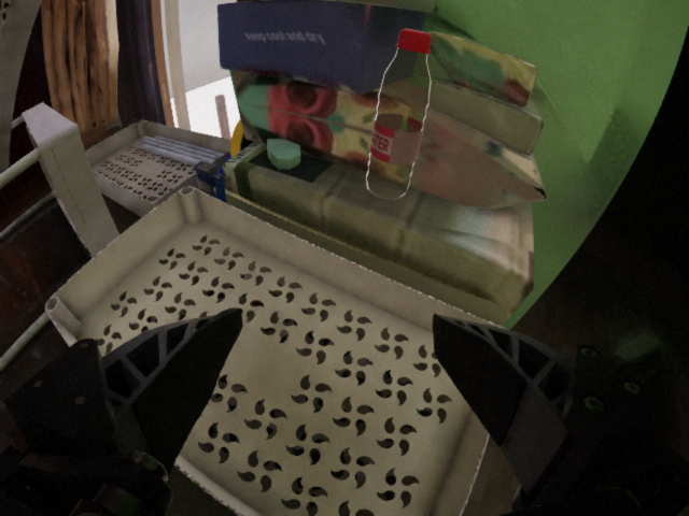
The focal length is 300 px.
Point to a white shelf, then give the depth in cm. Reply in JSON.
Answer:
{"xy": [66, 157], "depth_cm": 21.4}

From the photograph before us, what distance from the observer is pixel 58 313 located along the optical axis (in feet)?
0.589

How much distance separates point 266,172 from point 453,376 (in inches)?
10.33

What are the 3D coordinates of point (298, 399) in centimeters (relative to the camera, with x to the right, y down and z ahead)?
(-4.1, 12.8, 25.4)

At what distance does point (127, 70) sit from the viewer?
574 mm

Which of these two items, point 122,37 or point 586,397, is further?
point 122,37

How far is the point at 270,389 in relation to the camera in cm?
20.8

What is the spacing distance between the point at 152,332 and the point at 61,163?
0.984ft

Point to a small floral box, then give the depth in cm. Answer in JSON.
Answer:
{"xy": [477, 59], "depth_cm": 20.0}

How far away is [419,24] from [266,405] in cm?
38.7

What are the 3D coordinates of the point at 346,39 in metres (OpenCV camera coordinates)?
(0.001, -0.170, 0.194)

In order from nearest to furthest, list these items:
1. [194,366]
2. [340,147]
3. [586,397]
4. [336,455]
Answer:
[586,397], [194,366], [336,455], [340,147]

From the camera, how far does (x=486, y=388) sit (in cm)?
7.8

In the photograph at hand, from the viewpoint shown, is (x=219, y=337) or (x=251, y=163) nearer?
(x=219, y=337)

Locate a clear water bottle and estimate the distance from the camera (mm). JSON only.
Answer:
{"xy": [413, 88], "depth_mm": 193}

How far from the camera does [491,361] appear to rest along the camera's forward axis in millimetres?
77

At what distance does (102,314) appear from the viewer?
0.225 m

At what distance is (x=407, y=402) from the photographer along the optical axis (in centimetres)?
21.1

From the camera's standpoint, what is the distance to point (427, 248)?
252 millimetres

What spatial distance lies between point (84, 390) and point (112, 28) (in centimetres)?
80.4

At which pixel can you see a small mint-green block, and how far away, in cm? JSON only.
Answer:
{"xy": [287, 152], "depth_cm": 29.3}
